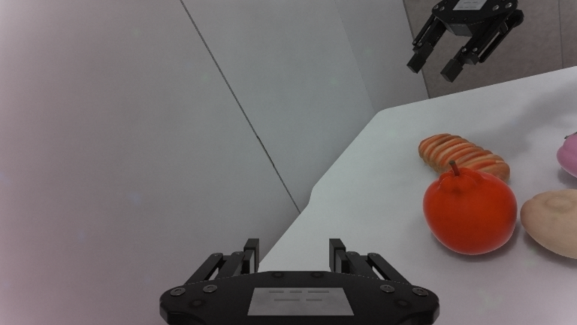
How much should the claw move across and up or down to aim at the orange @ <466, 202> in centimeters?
right 15.7 centimeters, up 1.8 centimeters
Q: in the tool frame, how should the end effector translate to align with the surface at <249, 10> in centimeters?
left 7.1 centimeters, up 32.0 centimeters
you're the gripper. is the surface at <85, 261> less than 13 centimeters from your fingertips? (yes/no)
no
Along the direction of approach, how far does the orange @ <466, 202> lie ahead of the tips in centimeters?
about 7.2 centimeters
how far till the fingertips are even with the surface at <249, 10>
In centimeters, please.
about 28.3 centimeters
